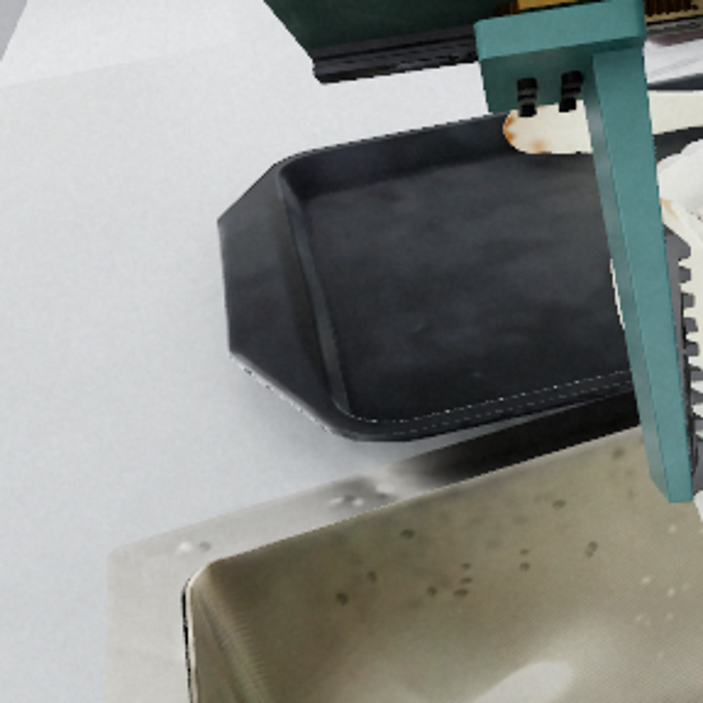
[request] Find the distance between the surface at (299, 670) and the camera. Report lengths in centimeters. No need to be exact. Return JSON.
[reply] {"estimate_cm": 31}
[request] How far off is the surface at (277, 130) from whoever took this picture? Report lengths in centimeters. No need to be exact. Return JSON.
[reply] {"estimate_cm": 63}
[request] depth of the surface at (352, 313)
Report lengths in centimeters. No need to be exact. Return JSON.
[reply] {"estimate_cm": 38}
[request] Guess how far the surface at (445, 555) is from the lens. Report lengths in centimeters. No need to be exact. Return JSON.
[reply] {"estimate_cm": 30}
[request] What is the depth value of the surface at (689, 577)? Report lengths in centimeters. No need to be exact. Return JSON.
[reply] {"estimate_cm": 34}
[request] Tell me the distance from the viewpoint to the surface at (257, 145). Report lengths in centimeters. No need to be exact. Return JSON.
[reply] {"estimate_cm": 61}
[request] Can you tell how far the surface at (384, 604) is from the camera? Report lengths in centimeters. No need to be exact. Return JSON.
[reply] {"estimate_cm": 31}
